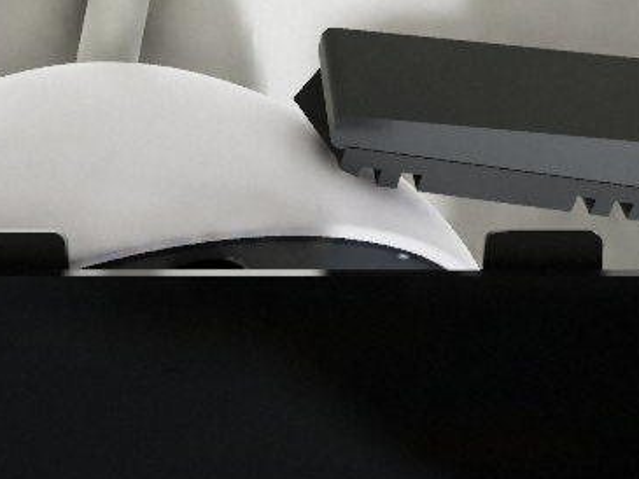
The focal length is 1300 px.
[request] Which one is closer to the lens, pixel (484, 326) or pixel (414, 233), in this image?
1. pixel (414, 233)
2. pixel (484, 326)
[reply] 2. pixel (484, 326)
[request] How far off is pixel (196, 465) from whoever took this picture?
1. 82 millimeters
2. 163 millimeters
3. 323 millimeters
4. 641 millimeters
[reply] 1. 82 millimeters
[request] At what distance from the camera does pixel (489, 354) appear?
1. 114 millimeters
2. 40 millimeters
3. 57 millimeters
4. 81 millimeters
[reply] 4. 81 millimeters
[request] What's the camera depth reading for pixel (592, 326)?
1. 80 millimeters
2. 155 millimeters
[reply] 1. 80 millimeters
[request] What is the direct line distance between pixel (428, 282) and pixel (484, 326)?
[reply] 4 millimeters
